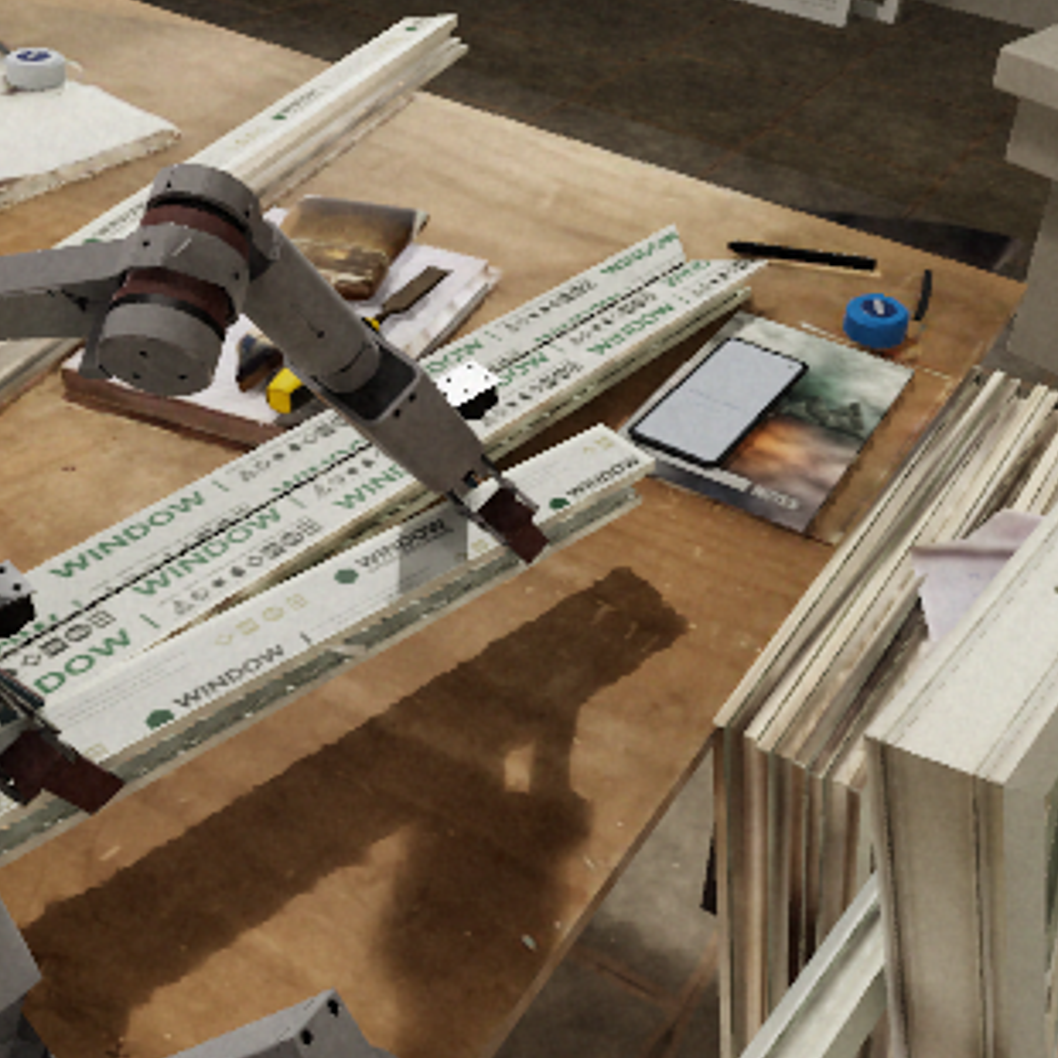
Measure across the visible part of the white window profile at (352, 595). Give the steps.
Real size ~ 6.4 cm
Edges: (331, 558), (384, 651)
Apparent size = sqrt((384 - 331)**2 + (651 - 558)**2) = 107 px
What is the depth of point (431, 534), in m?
0.80
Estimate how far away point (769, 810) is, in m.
0.84
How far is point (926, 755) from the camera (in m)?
0.53
